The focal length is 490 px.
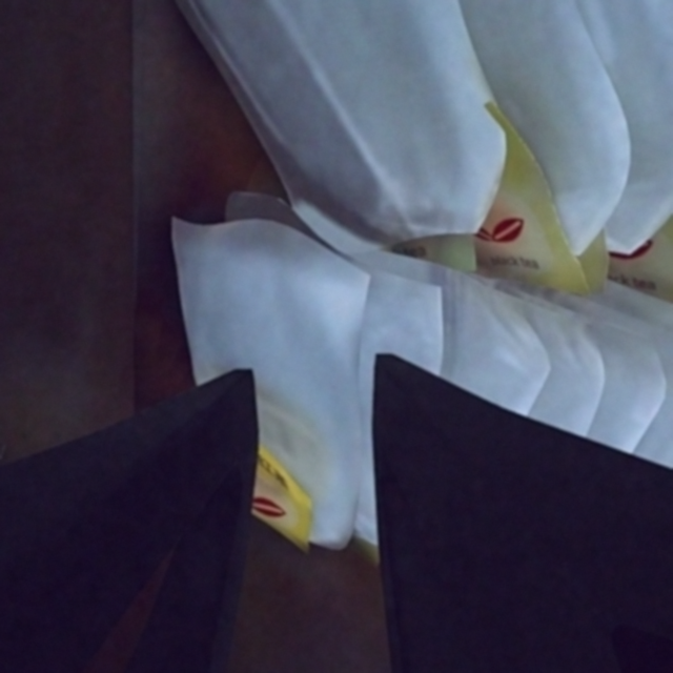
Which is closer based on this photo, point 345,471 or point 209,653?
point 209,653

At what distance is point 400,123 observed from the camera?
0.197 ft

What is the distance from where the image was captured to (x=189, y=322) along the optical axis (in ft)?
0.278

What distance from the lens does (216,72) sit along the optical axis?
0.078m

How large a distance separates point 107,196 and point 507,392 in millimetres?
65

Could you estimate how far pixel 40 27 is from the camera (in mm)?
52

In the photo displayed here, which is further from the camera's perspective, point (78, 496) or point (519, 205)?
point (519, 205)

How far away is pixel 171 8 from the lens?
0.244 feet

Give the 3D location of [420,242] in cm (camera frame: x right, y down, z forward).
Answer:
(1.3, -1.4, 7.5)

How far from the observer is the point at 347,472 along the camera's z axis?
77 millimetres

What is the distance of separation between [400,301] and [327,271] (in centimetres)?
1.1

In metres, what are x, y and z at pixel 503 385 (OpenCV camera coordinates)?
(0.021, 0.006, 0.064)

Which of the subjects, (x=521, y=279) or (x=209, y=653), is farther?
(x=521, y=279)

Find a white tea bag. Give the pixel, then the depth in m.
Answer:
[311,339], 0.067 m

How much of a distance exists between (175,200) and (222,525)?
5.6 centimetres

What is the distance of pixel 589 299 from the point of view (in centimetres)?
7.6

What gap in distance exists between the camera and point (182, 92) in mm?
79

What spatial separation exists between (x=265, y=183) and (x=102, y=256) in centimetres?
2.9
